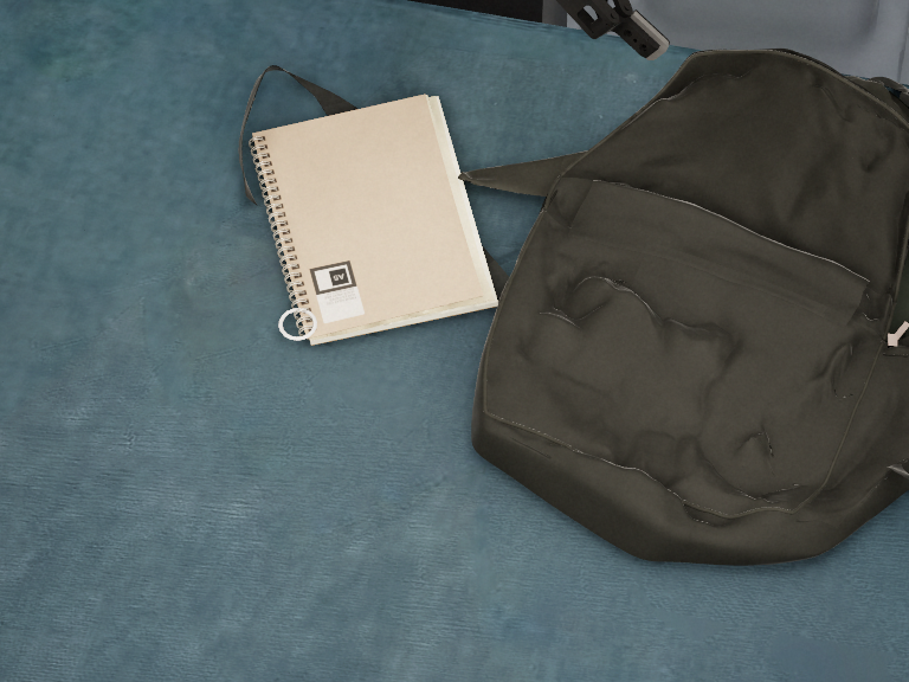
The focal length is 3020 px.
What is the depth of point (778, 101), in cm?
238.1
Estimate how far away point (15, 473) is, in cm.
228.8
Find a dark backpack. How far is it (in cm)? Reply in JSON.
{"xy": [652, 276], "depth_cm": 235.3}
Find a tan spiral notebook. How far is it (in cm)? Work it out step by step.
Location: (414, 246)
Edges: (275, 241), (467, 198)
Size in pixels = sqrt((467 - 275)**2 + (241 - 198)**2) = 197 px
Real size ~ 15.7 cm
Depth = focal length * real size / size in pixels = 3020 * 15.7 / 197 = 240.7 cm
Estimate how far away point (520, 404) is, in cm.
227.7
